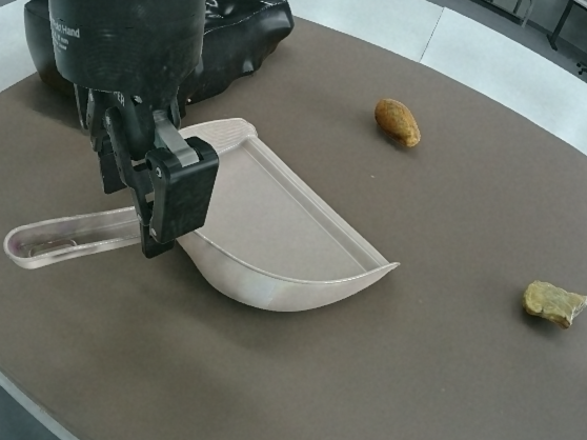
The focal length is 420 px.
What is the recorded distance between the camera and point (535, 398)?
343mm

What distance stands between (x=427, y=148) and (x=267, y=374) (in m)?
0.39

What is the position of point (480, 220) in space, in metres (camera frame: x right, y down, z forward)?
(0.233, 0.002, 0.493)

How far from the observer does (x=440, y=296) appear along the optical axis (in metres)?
0.40

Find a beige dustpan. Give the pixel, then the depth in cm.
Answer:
[257,225], 39.2 cm

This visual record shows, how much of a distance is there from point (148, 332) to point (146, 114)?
0.607ft

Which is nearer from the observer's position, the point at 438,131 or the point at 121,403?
the point at 121,403

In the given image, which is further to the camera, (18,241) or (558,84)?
(558,84)

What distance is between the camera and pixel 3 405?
80.4 centimetres

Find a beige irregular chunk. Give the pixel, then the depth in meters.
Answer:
(534, 297), 0.402 meters

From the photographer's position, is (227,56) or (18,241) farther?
(227,56)

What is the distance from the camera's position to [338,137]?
20.58 inches

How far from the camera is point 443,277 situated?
0.42 meters

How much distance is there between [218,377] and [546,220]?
0.49 m

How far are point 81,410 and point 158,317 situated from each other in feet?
0.31

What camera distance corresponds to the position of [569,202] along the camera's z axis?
579mm

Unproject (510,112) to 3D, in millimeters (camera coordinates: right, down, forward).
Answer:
(422, -201, 726)

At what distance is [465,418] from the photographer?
0.32 meters

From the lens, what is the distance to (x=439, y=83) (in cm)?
71.7
